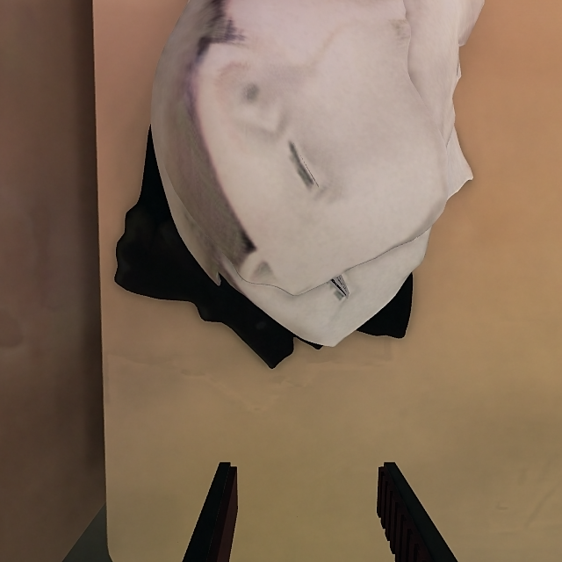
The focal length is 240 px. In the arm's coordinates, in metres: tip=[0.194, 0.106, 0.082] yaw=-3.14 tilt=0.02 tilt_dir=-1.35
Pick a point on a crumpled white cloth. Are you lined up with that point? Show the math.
Crumpled white cloth: at (335, 181)
Where the gripper would land: (291, 350)
Error right in the image ≈ 0.021 m
Error up in the image ≈ 0.145 m
Image right, in the arm's axes = (cos(yaw), sin(yaw)) = (cos(-3.14), sin(-3.14)) = (-1.000, -0.002)
Image up, in the arm's axes = (-sin(yaw), cos(yaw)) = (0.002, -1.000)
Move = error right × image right + error up × image up = 0.021 × (-1.000, -0.002) + 0.145 × (0.002, -1.000) = (-0.021, -0.145) m
Goal = tip + move = (0.194, 0.106) + (-0.021, -0.145) = (0.173, -0.039) m
Length of the move = √((-0.021)² + (-0.145)²) = 0.147 m
Lined up (within 0.02 m)? 0.147 ≥ 0.02, so no
